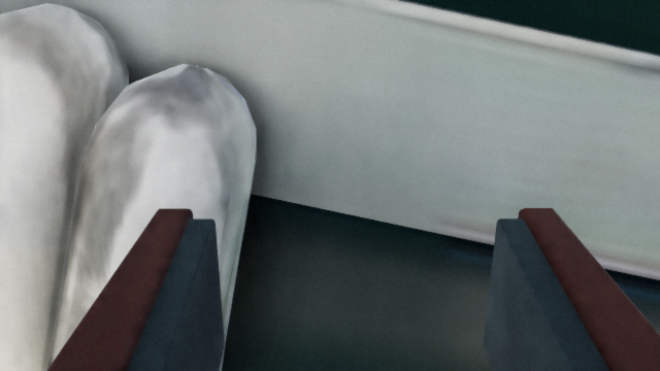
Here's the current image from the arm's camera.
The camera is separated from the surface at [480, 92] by 6.2 in.
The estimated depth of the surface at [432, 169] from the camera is 6.3 in.
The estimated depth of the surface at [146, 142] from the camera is 4.9 in.
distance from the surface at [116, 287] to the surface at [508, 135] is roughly 4.4 in
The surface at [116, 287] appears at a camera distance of 2.7 in.
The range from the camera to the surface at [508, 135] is 6.2 in.
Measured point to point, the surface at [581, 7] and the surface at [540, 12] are 0.4 in apart.
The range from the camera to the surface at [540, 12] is 6.5 in.
